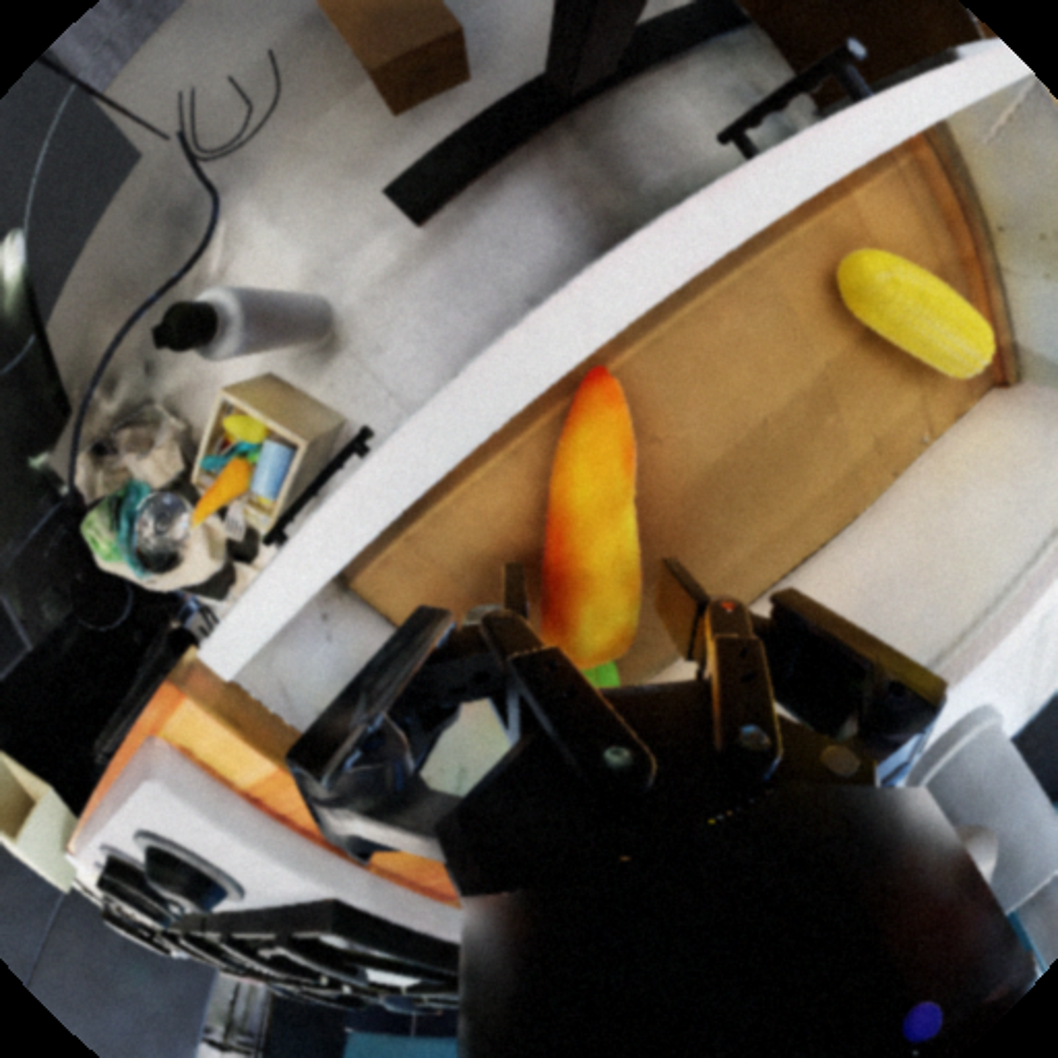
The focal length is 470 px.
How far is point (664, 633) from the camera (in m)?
0.203
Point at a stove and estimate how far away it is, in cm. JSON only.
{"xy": [236, 941], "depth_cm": 12.3}
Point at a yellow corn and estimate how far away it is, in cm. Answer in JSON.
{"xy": [955, 327], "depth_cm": 11.3}
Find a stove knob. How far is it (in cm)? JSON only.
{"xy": [166, 879], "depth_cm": 9.6}
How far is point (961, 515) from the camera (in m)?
0.138
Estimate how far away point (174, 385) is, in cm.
56.5
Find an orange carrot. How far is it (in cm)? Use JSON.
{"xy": [575, 610], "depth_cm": 15.3}
